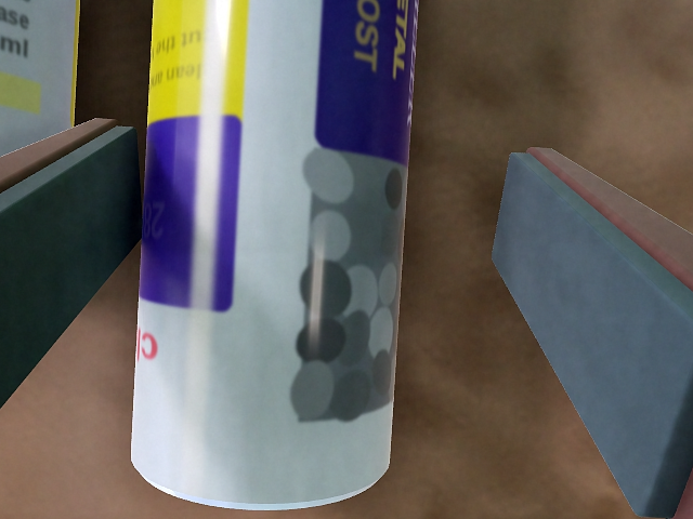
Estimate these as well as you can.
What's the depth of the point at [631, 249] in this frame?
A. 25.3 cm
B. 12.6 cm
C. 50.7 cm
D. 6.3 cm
D

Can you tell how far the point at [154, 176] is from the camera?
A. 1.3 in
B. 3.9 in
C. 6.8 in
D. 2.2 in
B

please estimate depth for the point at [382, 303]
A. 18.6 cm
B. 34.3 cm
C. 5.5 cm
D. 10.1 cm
D

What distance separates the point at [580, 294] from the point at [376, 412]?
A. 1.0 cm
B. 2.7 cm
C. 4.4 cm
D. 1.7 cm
C

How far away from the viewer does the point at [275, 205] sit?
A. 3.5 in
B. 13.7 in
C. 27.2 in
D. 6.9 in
A

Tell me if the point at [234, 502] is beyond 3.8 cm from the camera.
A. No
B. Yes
B

